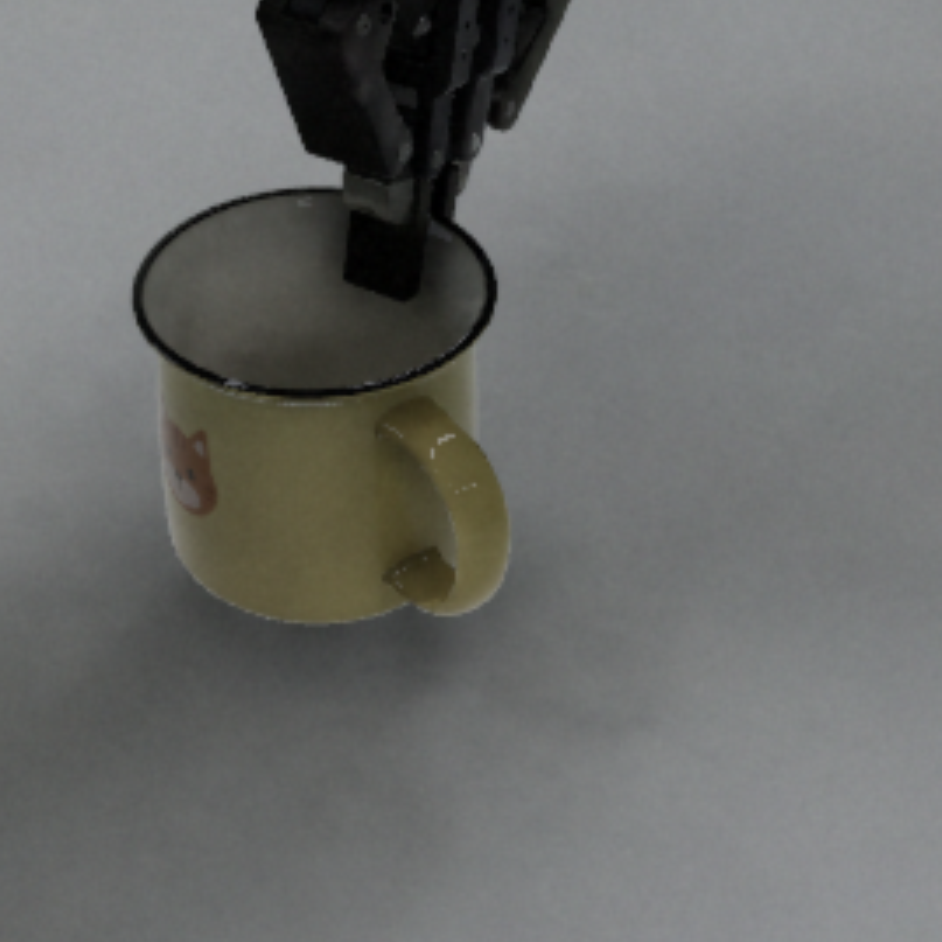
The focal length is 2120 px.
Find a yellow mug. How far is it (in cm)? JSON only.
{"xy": [320, 404], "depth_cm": 52.4}
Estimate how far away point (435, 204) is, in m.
0.586
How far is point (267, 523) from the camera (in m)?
0.548
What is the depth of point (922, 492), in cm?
65.9
